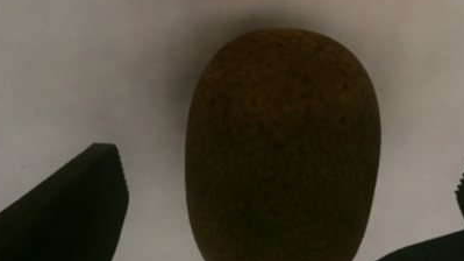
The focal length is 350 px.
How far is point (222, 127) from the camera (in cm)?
7.5
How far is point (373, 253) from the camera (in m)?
0.16
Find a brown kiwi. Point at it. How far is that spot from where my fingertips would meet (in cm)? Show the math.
Where the fingertips would meet: at (295, 169), depth ≈ 9.5 cm
Brown kiwi: at (308, 185), depth ≈ 7.2 cm
Forward = object depth - fingertip depth = 7.2 - 9.5 = -2.3 cm
Right of the fingertips ≈ 0.1 cm
Down from the fingertips ≈ -0.1 cm
Total distance = √(forward² + right² + down²) = √((-2.3)² + 0.1² + (-0.1)²) = 2.3 cm
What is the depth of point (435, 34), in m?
0.12
